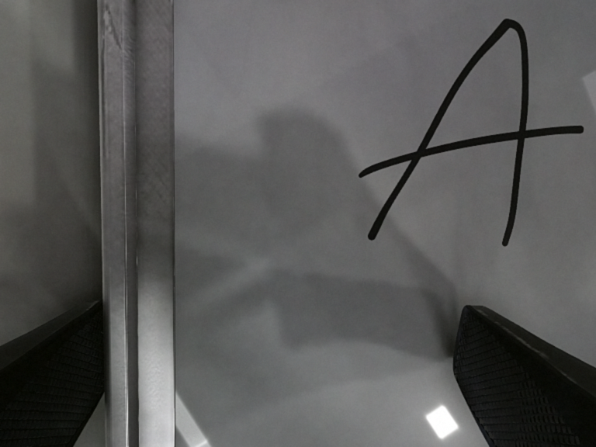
wrist frame vert delta from the gripper axis to the spot at (x=561, y=206) (m; positive means down): -0.030
Fingers up or down in cam image for the spot at (x=26, y=90): up
the spot at (x=325, y=49) alignment move from the gripper's centerline (m; use signs: + is right and down): [0.010, -0.077]
fingertip approach distance the spot at (x=561, y=206) (m): 0.022
